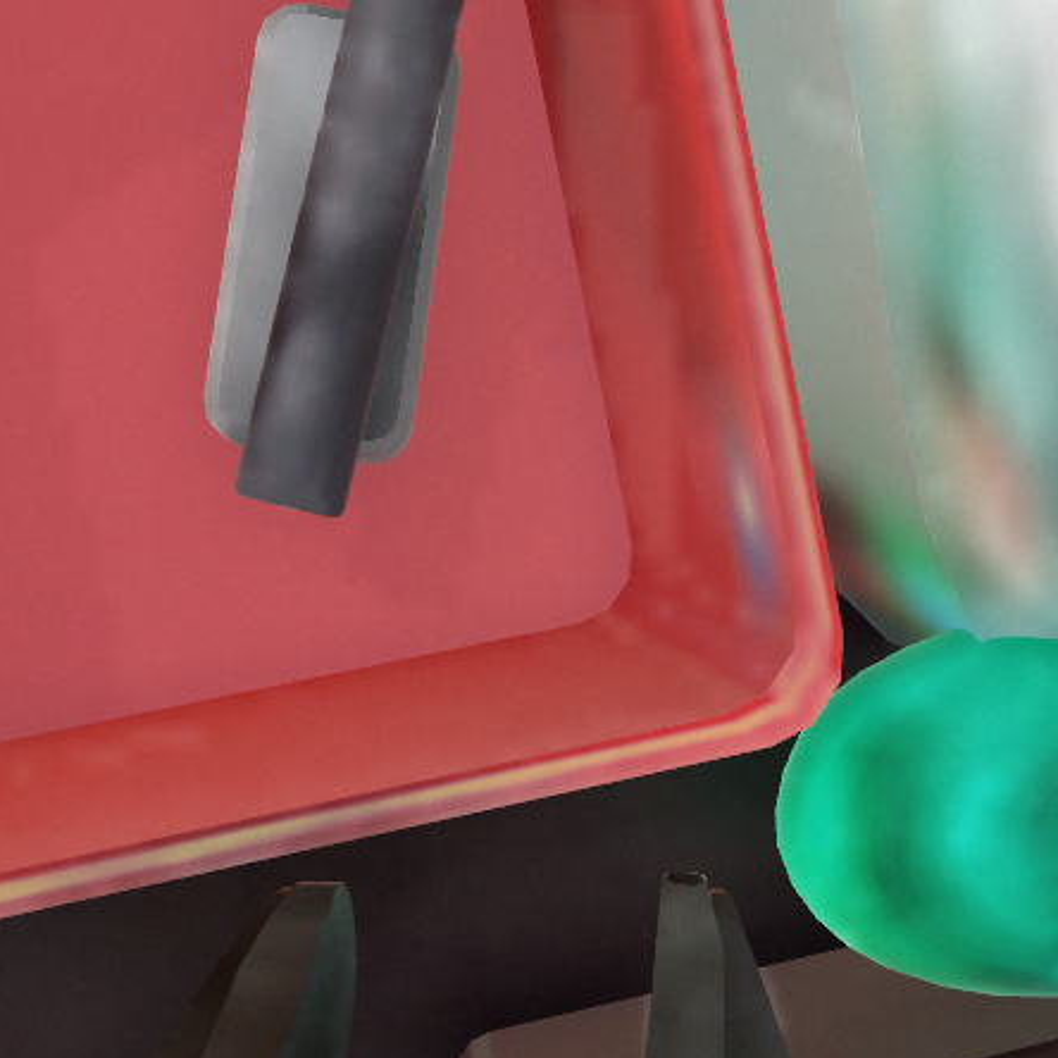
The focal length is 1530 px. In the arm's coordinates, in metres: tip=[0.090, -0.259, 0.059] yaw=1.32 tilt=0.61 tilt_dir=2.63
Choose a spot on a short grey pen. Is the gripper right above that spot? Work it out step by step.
Short grey pen: at (303, 442)
Going straight down, the gripper lands at: (455, 743)
Gap right in the image: about -0.014 m
Gap up in the image: about 0.030 m
Image right, in the arm's axes = (cos(yaw), sin(yaw)) = (cos(1.32), sin(1.32)) = (0.248, 0.969)
Image up, in the arm's axes = (-sin(yaw), cos(yaw)) = (-0.969, 0.248)
Move = gap right * image right + gap up * image up = -0.014 * (0.248, 0.969) + 0.030 * (-0.969, 0.248) = (-0.033, -0.006) m
Target = tip + move = (0.090, -0.259) + (-0.033, -0.006) = (0.057, -0.265) m
Distance to move = sqrt((-0.033)^2 + (-0.006)^2) = 0.034 m
Lined up (within 0.02 m)? 0.034 >= 0.02, so no
